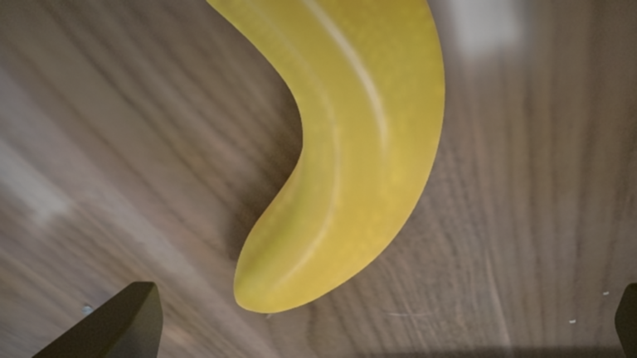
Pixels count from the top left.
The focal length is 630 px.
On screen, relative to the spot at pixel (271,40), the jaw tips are lower.
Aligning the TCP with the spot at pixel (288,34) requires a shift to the left.
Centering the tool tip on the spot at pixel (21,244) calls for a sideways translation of 4.6 inches to the left.
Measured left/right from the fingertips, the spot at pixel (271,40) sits 0.8 inches to the left.
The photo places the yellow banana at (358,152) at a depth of 5.4 inches.
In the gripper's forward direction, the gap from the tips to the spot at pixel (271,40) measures 1.3 inches.
